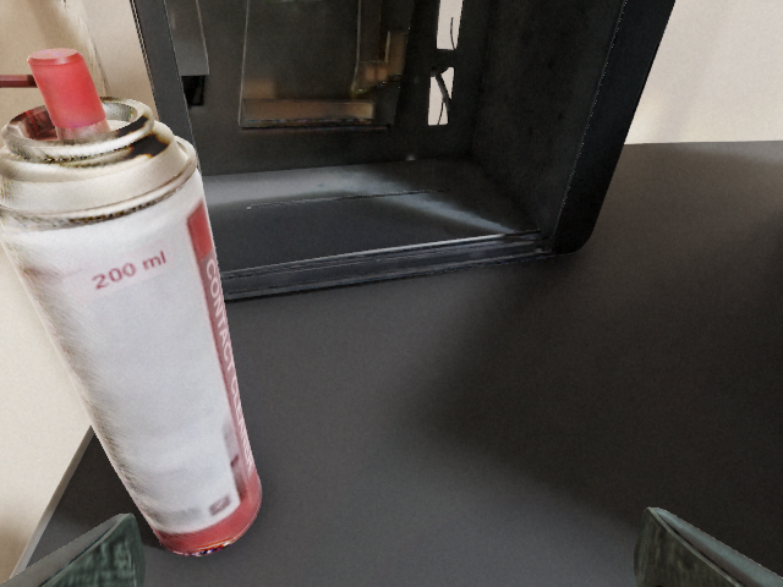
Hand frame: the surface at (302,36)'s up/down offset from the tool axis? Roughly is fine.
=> up by 0.12 metres
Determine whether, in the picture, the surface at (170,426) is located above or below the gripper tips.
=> above
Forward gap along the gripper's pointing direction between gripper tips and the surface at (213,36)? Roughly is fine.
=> 0.35 metres
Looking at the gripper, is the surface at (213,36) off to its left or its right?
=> left
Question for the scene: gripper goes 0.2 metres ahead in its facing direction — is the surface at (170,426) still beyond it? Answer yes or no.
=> no
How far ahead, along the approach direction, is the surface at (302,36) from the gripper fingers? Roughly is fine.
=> 0.35 metres
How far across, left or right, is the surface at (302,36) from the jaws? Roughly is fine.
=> left by 0.06 metres
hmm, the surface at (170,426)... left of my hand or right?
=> left
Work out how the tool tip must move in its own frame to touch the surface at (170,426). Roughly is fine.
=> left by 0.07 metres / down by 0.02 metres / forward by 0.07 metres
